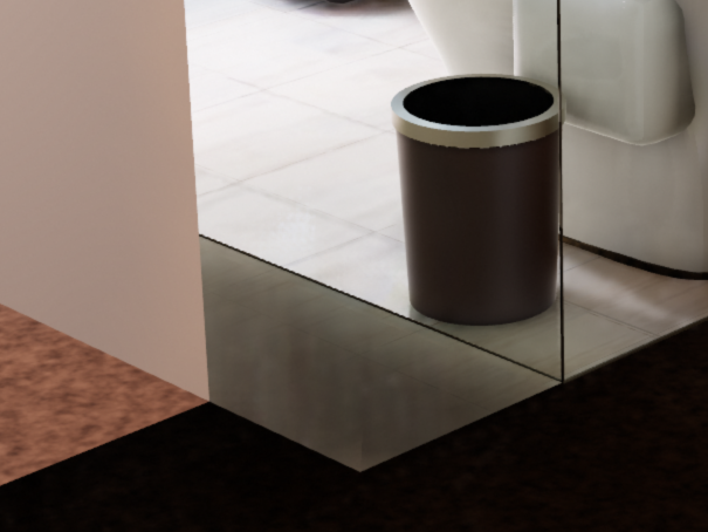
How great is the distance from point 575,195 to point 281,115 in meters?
0.73

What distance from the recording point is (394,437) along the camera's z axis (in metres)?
3.35

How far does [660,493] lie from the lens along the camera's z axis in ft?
10.47

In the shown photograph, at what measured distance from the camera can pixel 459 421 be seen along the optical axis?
338.2 centimetres

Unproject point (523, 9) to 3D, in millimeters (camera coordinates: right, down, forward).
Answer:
(229, -345, 3704)

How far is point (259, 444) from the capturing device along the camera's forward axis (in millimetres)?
3353

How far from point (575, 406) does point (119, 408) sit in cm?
56.8

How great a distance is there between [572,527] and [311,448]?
0.37m

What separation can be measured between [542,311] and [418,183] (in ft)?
0.82

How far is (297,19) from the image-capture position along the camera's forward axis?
194.06 inches

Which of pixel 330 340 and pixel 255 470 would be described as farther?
pixel 330 340

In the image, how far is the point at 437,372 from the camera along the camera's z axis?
351.7cm

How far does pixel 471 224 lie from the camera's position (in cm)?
358.5

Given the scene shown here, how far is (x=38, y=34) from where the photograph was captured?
3520mm

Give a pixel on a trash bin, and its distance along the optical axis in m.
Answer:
(488, 232), 3.588 m

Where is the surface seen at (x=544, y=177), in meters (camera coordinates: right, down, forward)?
(0.250, -0.116, 3.596)

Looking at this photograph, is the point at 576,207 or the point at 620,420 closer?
the point at 620,420

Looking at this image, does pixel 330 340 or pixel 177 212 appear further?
pixel 330 340
